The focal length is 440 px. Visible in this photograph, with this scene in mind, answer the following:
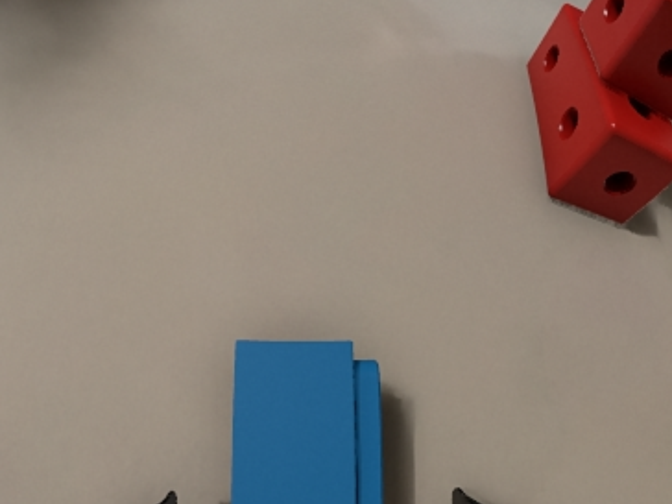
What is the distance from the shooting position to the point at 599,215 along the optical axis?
0.422ft

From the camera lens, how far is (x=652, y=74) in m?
0.097

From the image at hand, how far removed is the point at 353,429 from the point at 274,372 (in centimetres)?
1.6

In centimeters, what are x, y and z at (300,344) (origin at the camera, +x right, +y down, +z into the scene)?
(-0.6, 1.5, 7.1)

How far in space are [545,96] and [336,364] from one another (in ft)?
0.407

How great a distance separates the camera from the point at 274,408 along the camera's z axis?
0.220 feet

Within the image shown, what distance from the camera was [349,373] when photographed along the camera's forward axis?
7.0 cm

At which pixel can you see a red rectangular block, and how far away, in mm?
(628, 141), 100 mm

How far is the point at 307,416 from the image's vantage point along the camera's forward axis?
0.219ft

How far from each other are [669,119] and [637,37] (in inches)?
1.37

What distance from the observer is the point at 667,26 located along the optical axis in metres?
0.083

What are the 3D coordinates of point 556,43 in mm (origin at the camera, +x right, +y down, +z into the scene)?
(82, -73, 134)

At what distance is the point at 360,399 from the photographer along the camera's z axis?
0.071m

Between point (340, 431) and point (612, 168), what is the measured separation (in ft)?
0.340

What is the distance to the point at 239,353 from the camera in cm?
7.0

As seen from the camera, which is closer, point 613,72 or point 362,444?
point 362,444

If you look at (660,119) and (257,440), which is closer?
(257,440)

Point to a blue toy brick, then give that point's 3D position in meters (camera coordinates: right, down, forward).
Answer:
(285, 444), at (-0.007, 0.030, 0.065)
